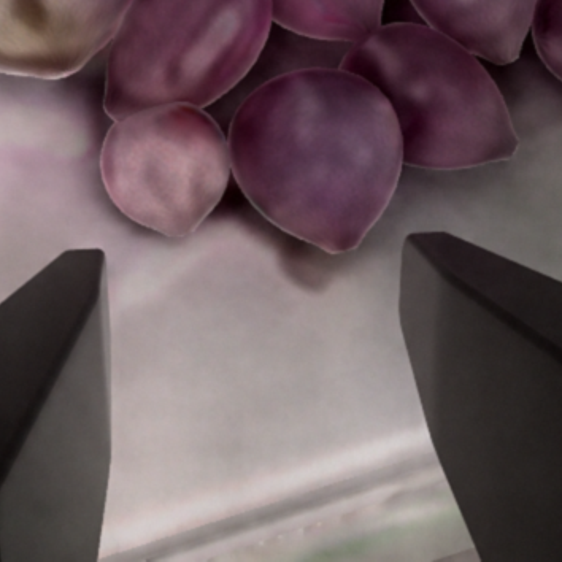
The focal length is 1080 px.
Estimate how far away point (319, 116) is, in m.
0.154
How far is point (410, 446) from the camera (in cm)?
15.9
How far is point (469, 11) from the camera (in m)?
0.169
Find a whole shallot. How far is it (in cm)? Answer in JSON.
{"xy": [178, 151], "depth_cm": 15.8}
